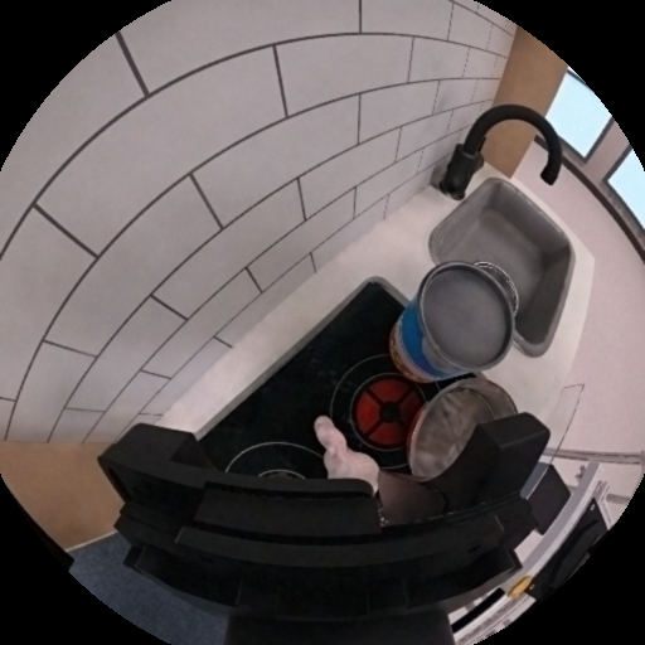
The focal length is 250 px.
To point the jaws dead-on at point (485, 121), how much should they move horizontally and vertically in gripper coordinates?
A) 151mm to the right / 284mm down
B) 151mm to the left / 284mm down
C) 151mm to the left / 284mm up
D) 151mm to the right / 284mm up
D
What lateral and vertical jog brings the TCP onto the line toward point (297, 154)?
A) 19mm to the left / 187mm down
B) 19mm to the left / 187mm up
B
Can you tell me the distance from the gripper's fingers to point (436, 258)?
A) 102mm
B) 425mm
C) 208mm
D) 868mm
C
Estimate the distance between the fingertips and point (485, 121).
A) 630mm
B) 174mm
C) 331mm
C
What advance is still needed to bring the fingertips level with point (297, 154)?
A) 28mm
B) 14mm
B
